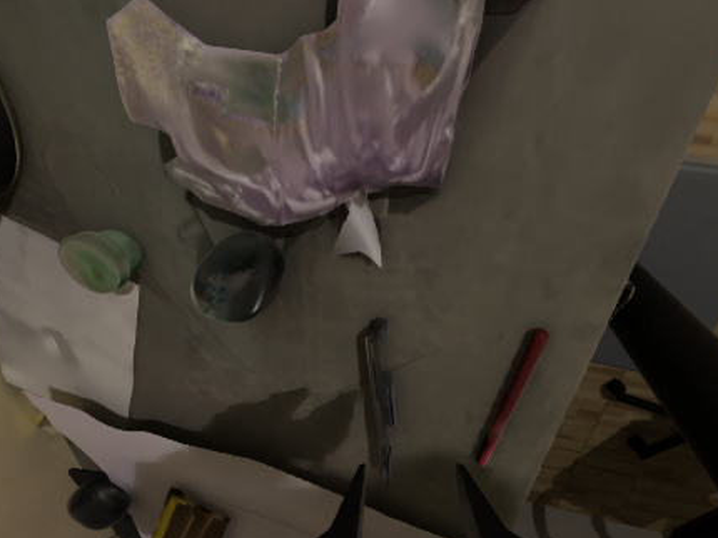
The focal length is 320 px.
- Image vertical correction to aim the gripper at the dark oval shell near (226, 298): up
- lateral gap from the fingertips to the dark oval shell near (226, 298): 9.7cm to the left
- the dark oval shell near (226, 298) forward separation from the gripper tips along the gripper's pointing direction: 6.5cm
- gripper line-up move for the brown grooved slab near (191, 522): 23.2cm to the left; 27.1cm down
- lateral correction for the red pen near (521, 378): 7.5cm to the right
